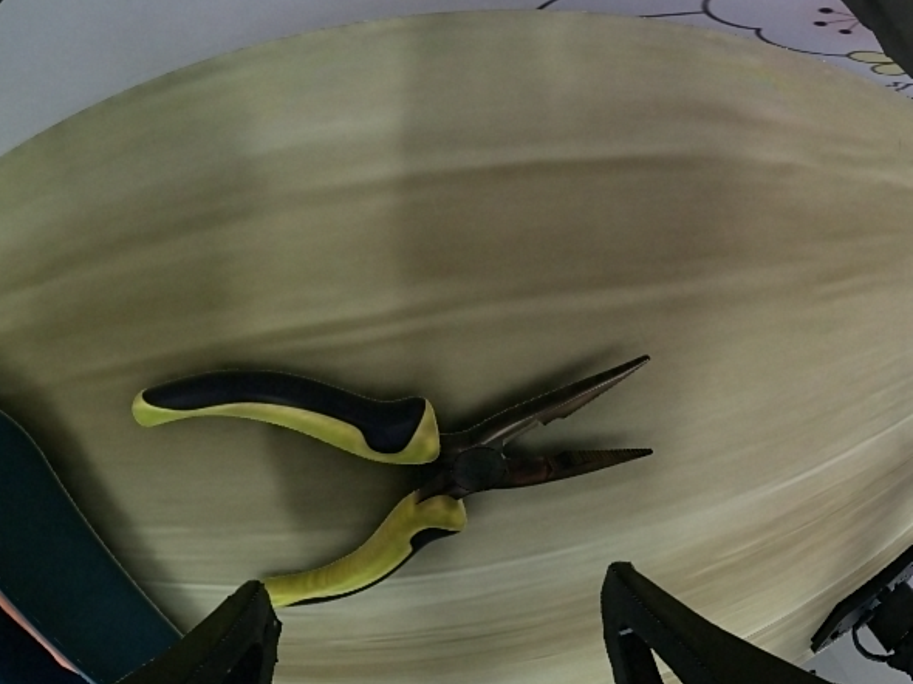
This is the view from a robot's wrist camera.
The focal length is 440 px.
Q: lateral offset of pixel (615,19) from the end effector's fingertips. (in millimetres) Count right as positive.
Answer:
49
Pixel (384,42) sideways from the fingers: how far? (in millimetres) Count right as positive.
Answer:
-12
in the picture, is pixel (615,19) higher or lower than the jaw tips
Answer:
higher
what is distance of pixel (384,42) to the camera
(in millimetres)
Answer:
91
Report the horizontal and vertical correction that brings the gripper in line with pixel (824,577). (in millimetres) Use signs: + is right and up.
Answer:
(301, -149)
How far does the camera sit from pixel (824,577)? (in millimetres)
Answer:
198
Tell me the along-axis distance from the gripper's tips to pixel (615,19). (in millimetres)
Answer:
51
